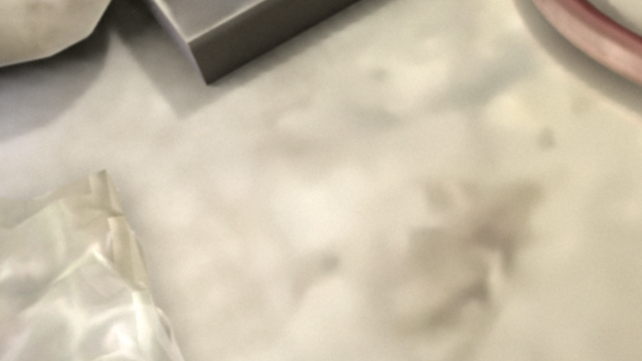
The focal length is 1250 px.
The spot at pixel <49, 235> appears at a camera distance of 235 mm.
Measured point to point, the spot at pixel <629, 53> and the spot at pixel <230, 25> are 80 mm apart.
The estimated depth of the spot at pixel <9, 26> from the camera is 255 mm.
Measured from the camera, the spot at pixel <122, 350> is 217 mm away.
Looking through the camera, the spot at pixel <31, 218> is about 239 mm away.
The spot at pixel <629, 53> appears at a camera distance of 237 mm.
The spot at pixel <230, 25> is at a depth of 255 mm.
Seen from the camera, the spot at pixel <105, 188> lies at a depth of 246 mm.
